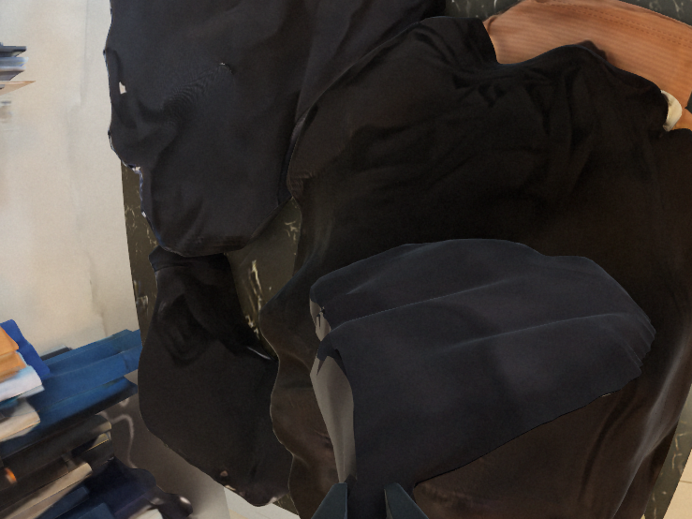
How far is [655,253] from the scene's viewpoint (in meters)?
0.354

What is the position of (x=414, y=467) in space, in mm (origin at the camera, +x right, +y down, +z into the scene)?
(16, 50, 103)

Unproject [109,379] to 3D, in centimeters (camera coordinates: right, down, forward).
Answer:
(-71.4, 35.1, 125.0)

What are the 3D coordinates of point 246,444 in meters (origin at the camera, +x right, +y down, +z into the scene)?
(-0.156, 0.286, 0.678)

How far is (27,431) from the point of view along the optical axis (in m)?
1.014

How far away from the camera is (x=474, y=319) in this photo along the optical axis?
7.60 inches

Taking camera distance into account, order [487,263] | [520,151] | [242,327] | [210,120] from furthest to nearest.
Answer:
1. [242,327]
2. [210,120]
3. [520,151]
4. [487,263]

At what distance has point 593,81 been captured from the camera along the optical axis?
36.1 cm

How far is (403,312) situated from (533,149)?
218mm

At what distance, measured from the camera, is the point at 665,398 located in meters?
0.347

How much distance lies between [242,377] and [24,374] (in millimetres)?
787

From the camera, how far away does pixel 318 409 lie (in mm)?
431

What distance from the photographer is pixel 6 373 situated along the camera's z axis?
3.338 ft

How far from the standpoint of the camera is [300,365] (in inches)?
17.94

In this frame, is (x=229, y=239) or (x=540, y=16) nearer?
(x=540, y=16)

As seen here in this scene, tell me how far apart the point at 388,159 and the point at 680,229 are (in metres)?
0.296

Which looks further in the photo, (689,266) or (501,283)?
(689,266)

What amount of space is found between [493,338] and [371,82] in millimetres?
353

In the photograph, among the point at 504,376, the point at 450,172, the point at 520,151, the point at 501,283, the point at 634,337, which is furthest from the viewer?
the point at 450,172

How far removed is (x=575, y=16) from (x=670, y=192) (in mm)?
200

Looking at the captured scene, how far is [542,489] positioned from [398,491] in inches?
12.07

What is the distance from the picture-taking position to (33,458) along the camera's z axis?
102.1cm

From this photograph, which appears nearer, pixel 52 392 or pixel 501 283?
pixel 501 283
